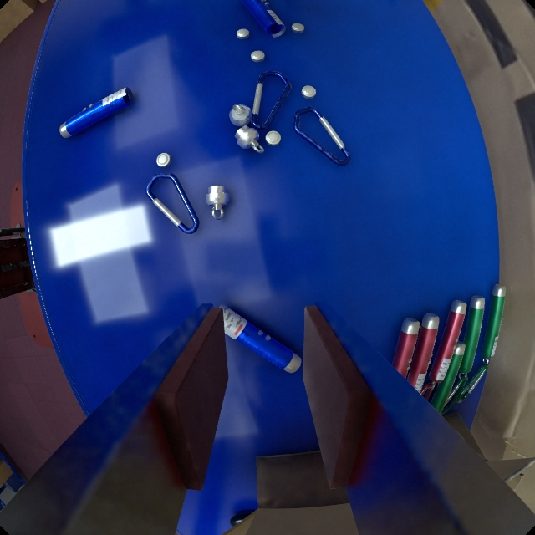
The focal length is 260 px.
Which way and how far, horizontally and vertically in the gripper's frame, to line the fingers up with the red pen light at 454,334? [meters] Right: 0.136 meters, down: 0.037 meters.
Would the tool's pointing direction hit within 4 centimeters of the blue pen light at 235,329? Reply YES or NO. YES.
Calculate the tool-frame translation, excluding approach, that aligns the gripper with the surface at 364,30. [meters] Right: 0.075 meters, up: 0.194 meters.
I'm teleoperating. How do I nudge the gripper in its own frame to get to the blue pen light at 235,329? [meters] Left: 0.017 meters, down: 0.024 meters, forward: 0.069 meters.
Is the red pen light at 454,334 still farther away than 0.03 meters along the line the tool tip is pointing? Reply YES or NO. YES.
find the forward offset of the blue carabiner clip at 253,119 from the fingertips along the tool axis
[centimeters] About 7.9 centimeters.
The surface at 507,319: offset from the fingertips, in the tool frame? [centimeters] Right: 21.3 centimeters, down: 3.5 centimeters, forward: 7.5 centimeters.
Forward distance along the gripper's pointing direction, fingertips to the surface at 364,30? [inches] About 3.3 inches.
